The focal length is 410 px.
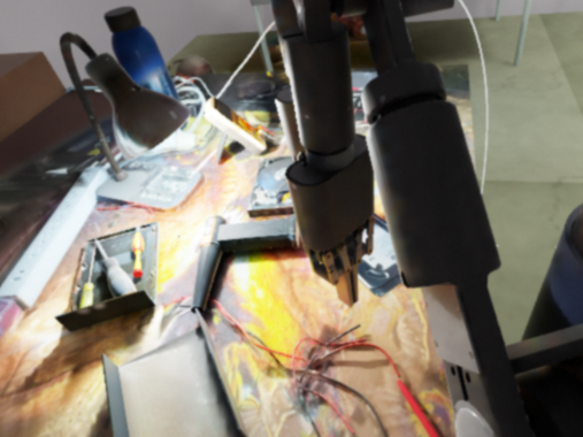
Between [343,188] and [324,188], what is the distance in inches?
0.99

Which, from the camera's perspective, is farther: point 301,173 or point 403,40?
point 301,173

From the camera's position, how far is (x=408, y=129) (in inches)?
8.82

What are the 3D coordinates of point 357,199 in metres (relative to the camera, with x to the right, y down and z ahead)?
(0.063, -0.018, 0.380)

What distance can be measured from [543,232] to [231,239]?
1295 millimetres

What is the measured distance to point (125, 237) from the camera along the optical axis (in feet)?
2.368

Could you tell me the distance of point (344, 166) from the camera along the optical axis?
34.7 centimetres

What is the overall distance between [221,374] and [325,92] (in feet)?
1.087

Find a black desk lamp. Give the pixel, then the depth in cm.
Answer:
[144, 132], 60.3 cm

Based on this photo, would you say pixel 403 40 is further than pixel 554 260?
No

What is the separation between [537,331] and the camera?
0.571 m

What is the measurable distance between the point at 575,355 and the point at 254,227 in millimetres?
477

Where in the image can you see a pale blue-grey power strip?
(27,269)

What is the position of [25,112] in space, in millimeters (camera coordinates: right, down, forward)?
(-710, -289, 1179)

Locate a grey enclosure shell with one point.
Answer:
(153, 392)

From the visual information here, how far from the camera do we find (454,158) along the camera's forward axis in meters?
0.220

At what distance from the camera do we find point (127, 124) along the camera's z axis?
1.988 feet

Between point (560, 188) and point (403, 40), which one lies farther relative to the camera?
point (560, 188)

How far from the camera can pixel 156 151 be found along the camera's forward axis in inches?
35.53

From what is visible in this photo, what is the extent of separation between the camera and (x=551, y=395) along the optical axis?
0.684 feet
